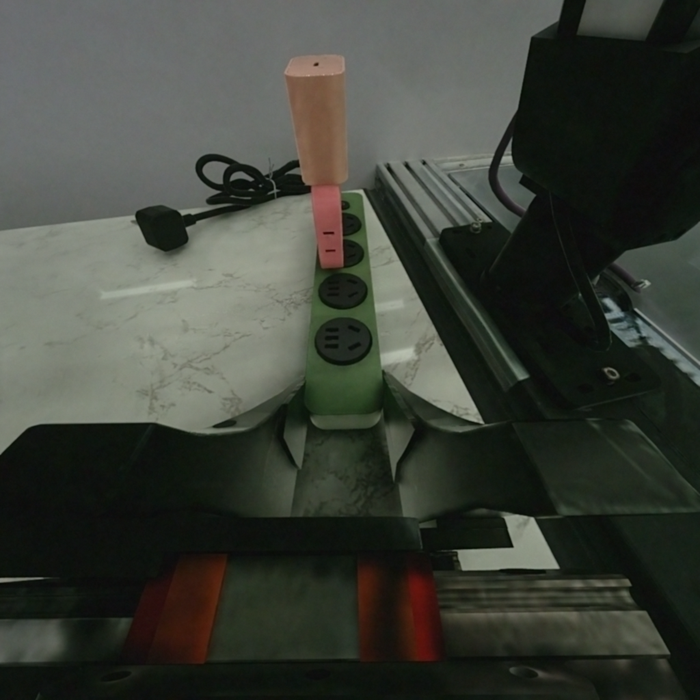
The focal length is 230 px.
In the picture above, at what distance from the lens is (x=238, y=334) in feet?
0.616

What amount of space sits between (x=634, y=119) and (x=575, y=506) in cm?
13.2

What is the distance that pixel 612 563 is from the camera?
0.384 feet

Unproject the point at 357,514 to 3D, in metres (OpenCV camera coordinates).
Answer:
(0.004, 0.088, 0.122)

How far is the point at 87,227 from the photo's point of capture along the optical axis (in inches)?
10.94

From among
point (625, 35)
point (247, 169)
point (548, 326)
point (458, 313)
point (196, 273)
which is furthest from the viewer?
point (247, 169)

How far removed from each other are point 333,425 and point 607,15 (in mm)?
196

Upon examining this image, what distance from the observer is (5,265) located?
0.791ft

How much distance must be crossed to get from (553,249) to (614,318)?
11.0 cm

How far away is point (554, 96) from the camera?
3.94 inches

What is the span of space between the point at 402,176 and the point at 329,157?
280 millimetres

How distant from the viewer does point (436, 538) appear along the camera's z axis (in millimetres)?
65

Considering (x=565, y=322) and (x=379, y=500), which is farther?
(x=565, y=322)

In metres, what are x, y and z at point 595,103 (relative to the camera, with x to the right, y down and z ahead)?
(0.094, -0.094, 0.088)

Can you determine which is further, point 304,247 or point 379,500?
point 304,247

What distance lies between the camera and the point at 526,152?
12.5 cm

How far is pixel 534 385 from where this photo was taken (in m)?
0.159
